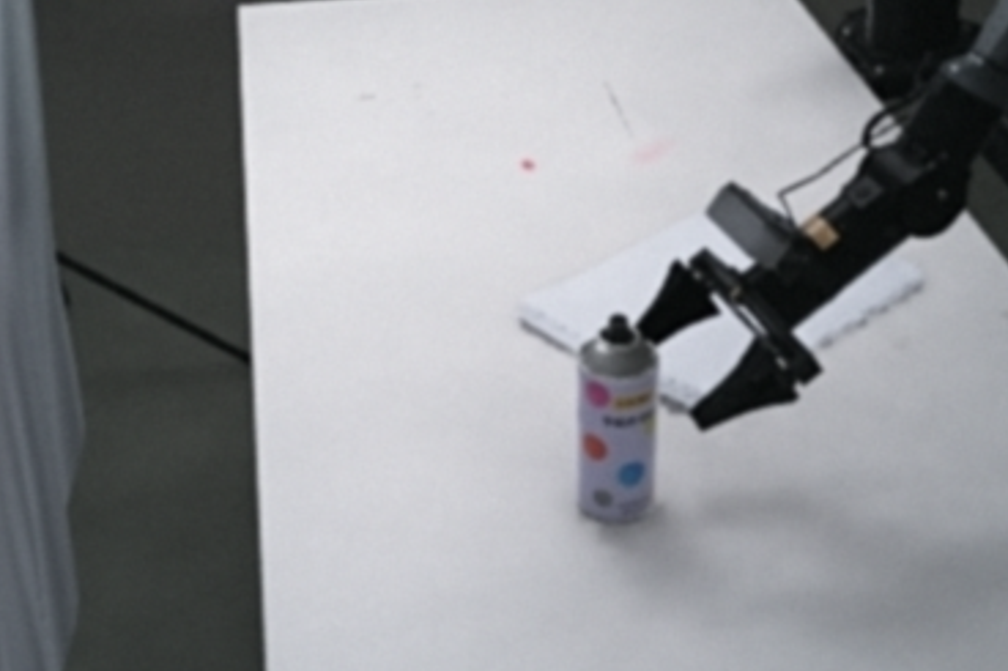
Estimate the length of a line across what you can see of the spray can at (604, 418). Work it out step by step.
Actual size ≈ 5.9 cm
Opposite edges: (575, 417), (657, 420)
Size in the image = sqrt((657 - 575)^2 + (420 - 417)^2) = 82 px
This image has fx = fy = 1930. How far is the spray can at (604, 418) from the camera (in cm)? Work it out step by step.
Distance = focal length * actual size / size in the image = 1930 * 5.9 / 82 = 138.9 cm
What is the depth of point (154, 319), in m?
3.081
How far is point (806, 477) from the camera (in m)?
1.482
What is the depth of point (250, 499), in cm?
267.0
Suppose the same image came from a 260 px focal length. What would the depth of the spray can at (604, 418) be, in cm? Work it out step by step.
Distance = focal length * actual size / size in the image = 260 * 5.9 / 82 = 18.7 cm
